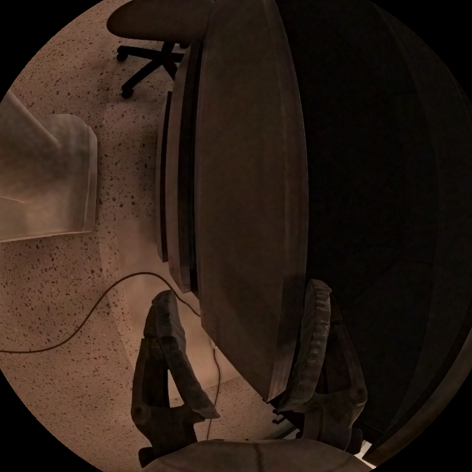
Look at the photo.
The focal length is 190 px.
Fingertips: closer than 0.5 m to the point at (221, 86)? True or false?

true

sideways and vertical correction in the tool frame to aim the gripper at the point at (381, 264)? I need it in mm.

It's 286 mm to the right and 93 mm down.

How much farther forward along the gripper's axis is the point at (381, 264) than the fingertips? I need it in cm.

Roughly 13 cm ahead of the tips.

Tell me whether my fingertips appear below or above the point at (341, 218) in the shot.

In the shot, the fingertips are below the point at (341, 218).

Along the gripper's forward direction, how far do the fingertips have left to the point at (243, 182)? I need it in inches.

Roughly 1 in ahead of the tips.

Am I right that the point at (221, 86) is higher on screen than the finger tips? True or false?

True.

